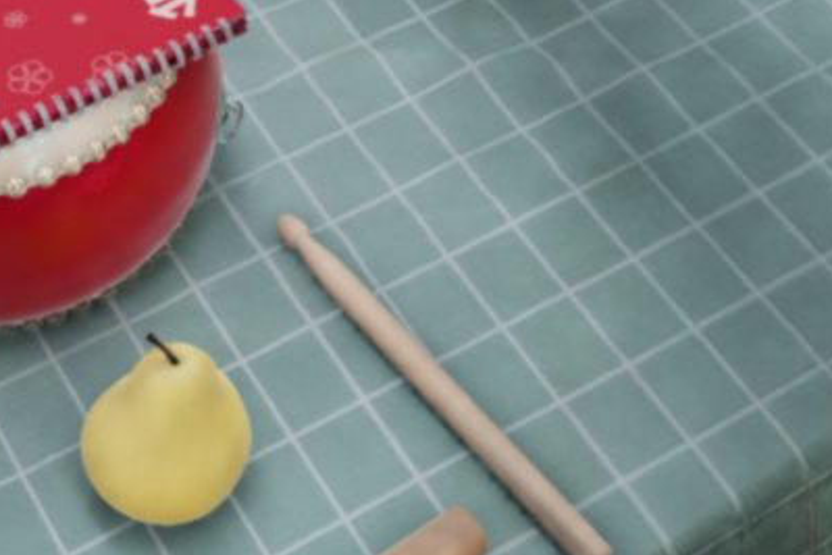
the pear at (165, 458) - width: 7.0 cm
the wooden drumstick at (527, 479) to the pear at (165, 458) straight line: 16.6 cm
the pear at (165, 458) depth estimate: 80.7 cm
